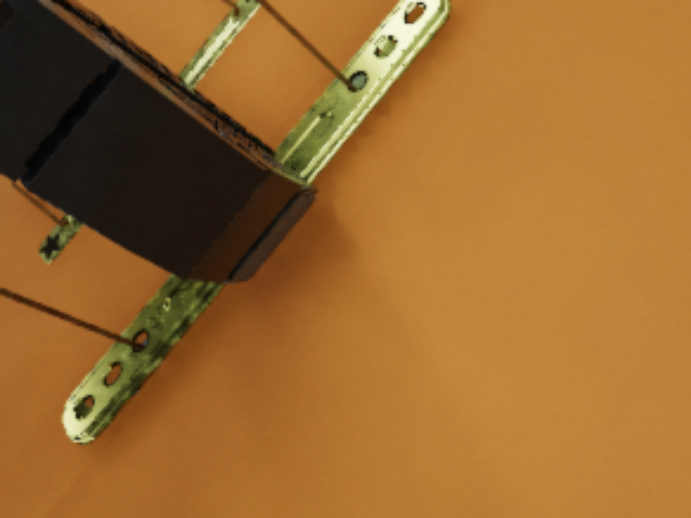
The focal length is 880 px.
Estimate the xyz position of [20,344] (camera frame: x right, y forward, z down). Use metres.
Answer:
(-0.092, 0.248, 0.024)

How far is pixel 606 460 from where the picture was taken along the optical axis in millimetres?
151

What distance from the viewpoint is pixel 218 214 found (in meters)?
0.15

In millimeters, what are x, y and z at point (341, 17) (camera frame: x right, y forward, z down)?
(-1, 225, -63)

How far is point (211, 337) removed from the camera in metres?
0.21

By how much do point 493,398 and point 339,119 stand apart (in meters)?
0.08

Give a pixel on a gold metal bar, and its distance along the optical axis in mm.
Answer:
[327, 117], 207 mm

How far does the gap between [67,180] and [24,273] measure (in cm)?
13.5

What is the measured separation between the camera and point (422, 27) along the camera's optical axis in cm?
20.1

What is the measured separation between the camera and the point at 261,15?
243 millimetres

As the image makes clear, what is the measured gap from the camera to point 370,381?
7.15 inches

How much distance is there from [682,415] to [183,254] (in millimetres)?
88

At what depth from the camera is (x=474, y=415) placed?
16.7 centimetres

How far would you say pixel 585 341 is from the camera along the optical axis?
16.0 cm
